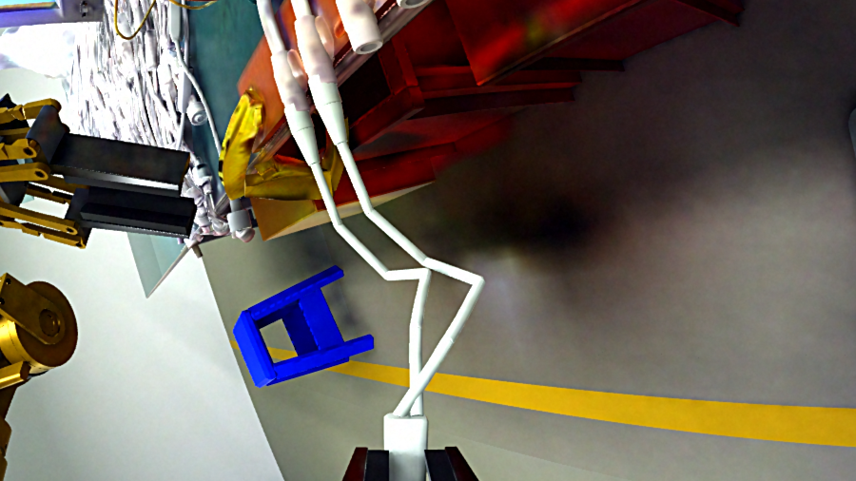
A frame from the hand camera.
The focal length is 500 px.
From the fingertips, how far forward (along the gripper axis) is the white small plug at column 323, row 100 (inches)? Format: JSON

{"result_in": 1.7}

Is the yellow clamp at column 237, row 144 left or right of the gripper, and by how much (inches)? Format: JSON Use signs: + is right.

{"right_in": -4.2}

In the robot's wrist image, does the tool tip move up or down to aim at the yellow clamp at column 237, row 144? Format: JSON

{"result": "up"}

